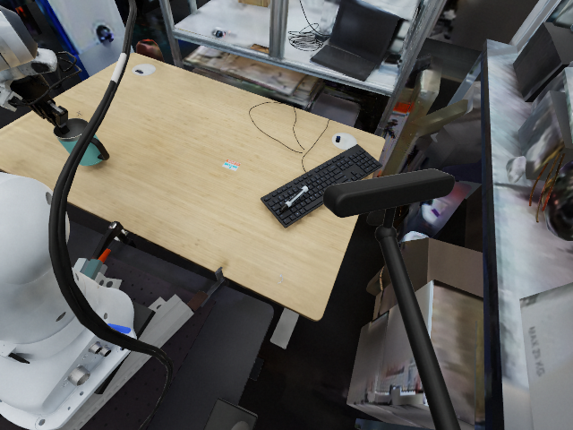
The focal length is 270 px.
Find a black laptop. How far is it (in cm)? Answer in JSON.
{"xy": [374, 38], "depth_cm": 134.8}
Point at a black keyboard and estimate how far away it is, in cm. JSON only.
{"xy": [351, 171], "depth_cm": 91.8}
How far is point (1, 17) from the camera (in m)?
0.496
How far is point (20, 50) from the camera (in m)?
0.526
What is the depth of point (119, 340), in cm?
22.8
